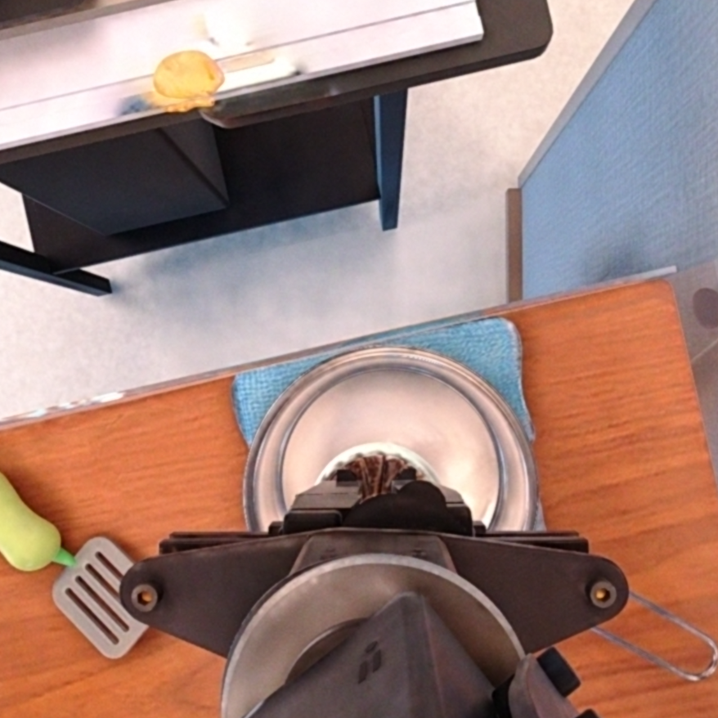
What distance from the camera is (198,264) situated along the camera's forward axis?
97.3 cm

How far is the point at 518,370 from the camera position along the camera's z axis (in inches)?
8.85

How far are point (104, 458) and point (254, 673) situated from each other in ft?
0.614

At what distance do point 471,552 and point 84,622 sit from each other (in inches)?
7.15

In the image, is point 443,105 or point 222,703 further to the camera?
point 443,105

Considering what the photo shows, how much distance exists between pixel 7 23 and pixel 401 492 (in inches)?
8.99

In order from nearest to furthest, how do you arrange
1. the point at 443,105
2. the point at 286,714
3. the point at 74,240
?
the point at 286,714, the point at 74,240, the point at 443,105

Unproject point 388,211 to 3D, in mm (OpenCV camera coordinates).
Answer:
(41, -207, 850)

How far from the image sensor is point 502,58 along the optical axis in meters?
0.247

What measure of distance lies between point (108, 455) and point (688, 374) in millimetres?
231

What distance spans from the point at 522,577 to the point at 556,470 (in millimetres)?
123

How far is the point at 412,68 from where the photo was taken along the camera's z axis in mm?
247

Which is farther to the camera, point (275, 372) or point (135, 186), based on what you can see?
point (135, 186)

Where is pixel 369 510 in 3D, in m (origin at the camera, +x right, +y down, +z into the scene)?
(0.002, 0.033, 0.131)

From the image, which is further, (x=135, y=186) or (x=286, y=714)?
(x=135, y=186)

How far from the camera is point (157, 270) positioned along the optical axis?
0.976m

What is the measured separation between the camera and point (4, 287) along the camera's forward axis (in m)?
0.986

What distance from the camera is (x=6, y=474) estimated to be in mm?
243

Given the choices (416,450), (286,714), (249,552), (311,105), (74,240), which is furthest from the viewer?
(74,240)

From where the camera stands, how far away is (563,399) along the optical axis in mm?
234

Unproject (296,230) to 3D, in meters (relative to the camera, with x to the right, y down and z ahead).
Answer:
(-0.099, -0.204, 0.968)

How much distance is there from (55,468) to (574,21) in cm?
103.1

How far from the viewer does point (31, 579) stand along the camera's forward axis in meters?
0.242
